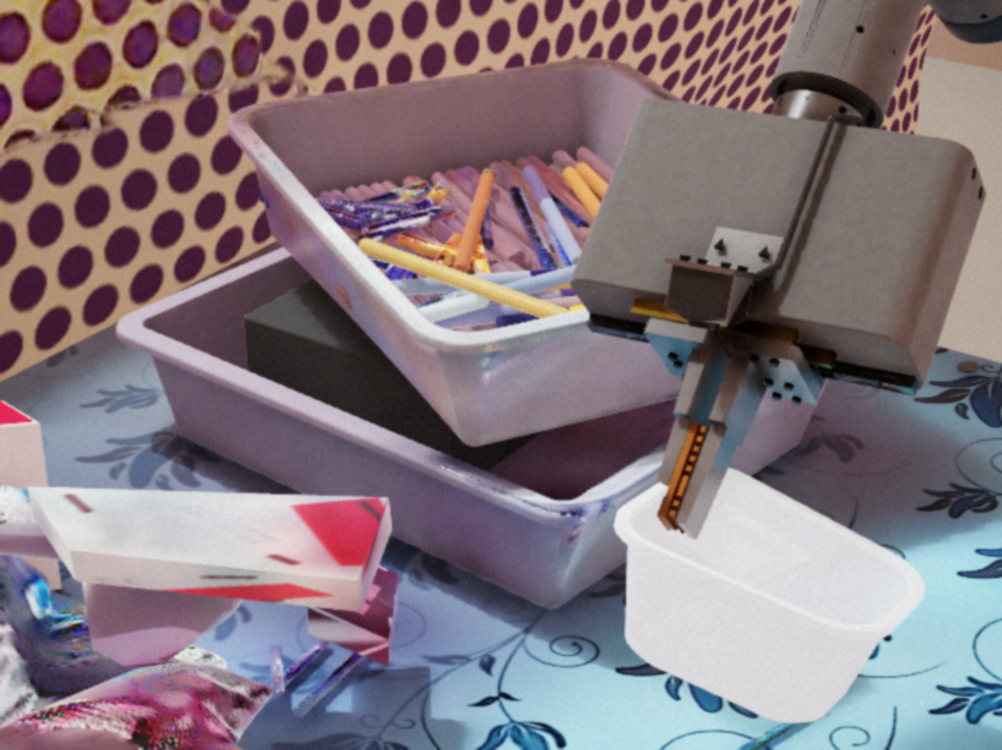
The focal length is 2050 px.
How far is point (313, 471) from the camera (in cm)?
105.2
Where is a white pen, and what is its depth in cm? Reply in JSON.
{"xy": [451, 305], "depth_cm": 99.8}
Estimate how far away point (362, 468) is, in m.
1.018
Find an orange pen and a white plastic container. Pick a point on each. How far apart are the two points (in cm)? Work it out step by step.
Orange pen: at (479, 210), depth: about 111.4 cm
White plastic container: at (800, 635), depth: about 69.1 cm
Difference in the image plane: about 20.9 cm
Depth difference = 111.4 - 69.1 = 42.3 cm
Straight-line distance = sqrt(difference in the image plane^2 + depth difference^2) = sqrt(20.9^2 + 42.3^2) = 47.2 cm
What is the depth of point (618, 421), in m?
1.138
